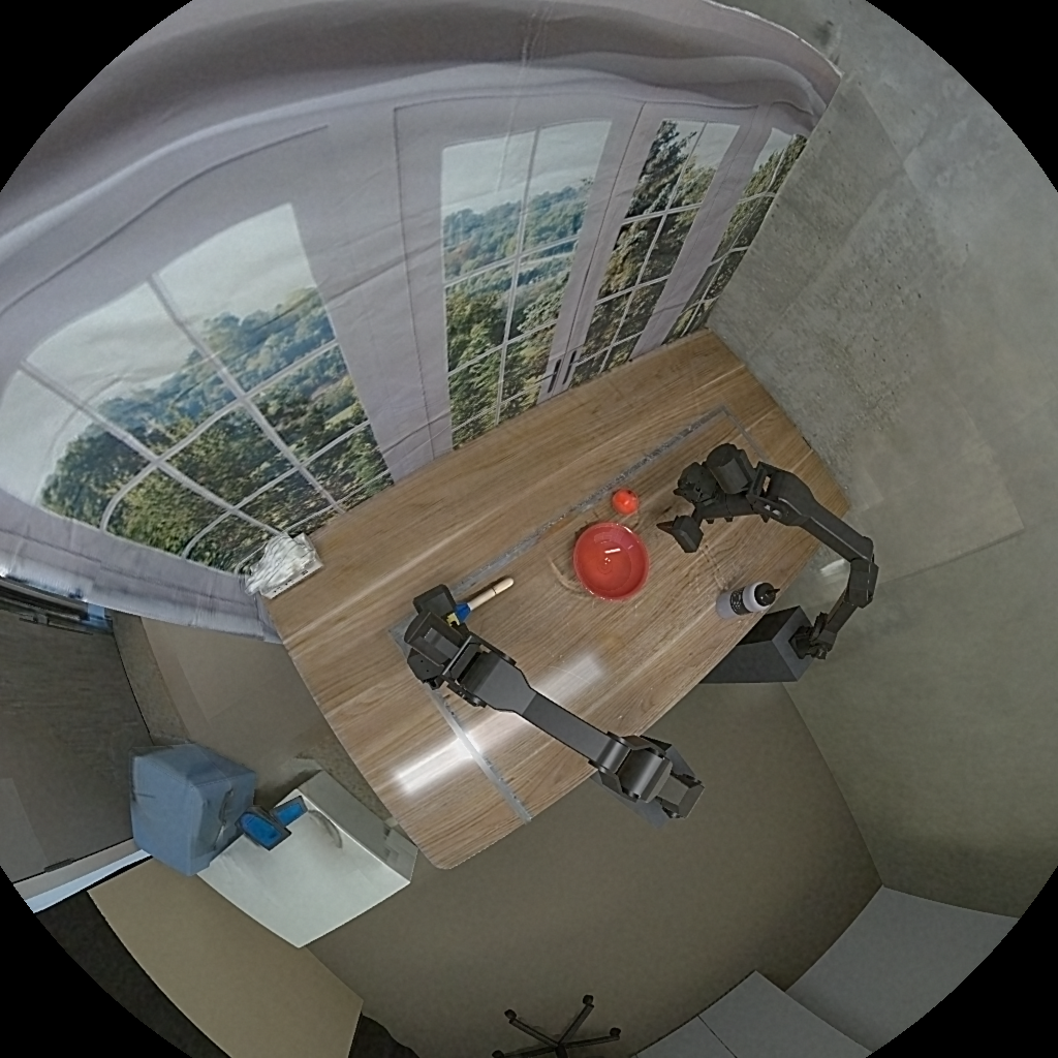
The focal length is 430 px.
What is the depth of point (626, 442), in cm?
102.2
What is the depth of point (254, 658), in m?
1.48
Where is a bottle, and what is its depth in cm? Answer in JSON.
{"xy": [743, 602], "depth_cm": 81.4}
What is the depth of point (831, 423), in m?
1.03
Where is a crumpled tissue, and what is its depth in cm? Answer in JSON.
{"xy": [282, 565], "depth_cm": 74.8}
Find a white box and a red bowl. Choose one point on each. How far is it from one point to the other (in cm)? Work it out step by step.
White box: at (351, 857), depth ~ 105.0 cm
Red bowl: at (614, 546), depth ~ 91.5 cm
Difference in the image plane ~ 129.3 cm
Depth difference = 105.0 - 91.5 = 13.5 cm
Distance = sqrt(difference in the image plane**2 + depth difference**2) = sqrt(129.3**2 + 13.5**2) = 130.0 cm
